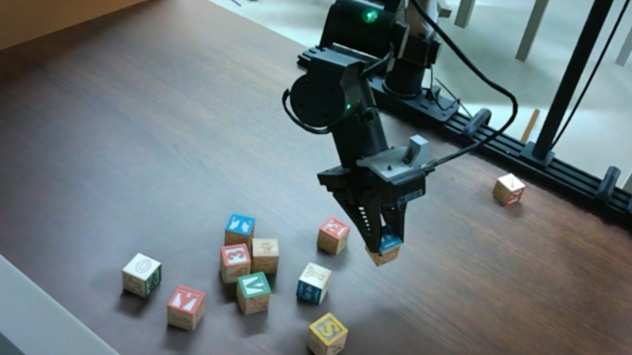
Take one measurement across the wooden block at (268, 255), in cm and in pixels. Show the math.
Physical span ≈ 3.3 cm
Opposite edges: (251, 255), (278, 255)
Span in pixels = 278 - 251 = 27 px
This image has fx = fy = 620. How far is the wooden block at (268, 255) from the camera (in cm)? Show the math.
Depth = focal length · physical span / span in pixels = 620 · 3.3 / 27 = 75.8 cm
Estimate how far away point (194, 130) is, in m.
0.936
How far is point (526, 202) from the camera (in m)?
0.920
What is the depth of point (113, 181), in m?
0.820
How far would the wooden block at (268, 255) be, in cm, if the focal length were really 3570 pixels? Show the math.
Depth = focal length · physical span / span in pixels = 3570 · 3.3 / 27 = 436.3 cm
